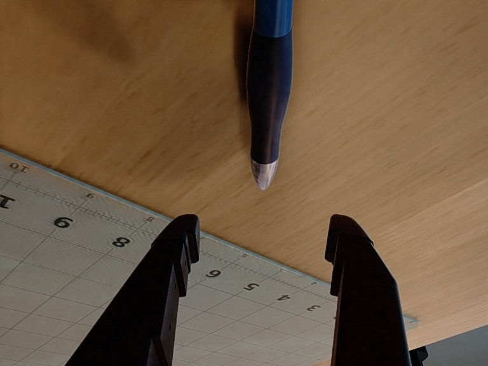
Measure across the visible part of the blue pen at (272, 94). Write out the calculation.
True span ~ 1.2 cm
Edge pixels: (246, 93), (289, 95)
Apparent span = sqrt((289 - 246)**2 + (95 - 93)**2) = 43 px
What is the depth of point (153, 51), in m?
0.12
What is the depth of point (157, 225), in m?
0.18
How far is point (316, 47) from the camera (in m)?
0.12
